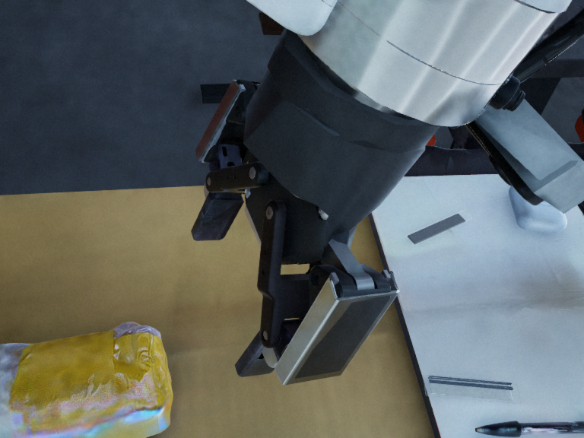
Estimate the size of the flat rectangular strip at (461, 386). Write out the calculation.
Real span: about 6.7 cm
Edge pixels: (424, 383), (520, 392)
Span in the image = sqrt((520 - 424)^2 + (392 - 383)^2) = 96 px
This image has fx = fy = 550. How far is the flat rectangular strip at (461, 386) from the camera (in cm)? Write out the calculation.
Distance from the camera = focal length * real span / span in the image = 550 * 6.7 / 96 = 38.4 cm
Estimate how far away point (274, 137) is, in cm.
21.7
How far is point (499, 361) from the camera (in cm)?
40.3
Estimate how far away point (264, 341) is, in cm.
25.9
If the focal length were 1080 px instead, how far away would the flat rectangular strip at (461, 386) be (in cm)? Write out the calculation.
Distance from the camera = focal length * real span / span in the image = 1080 * 6.7 / 96 = 75.4 cm
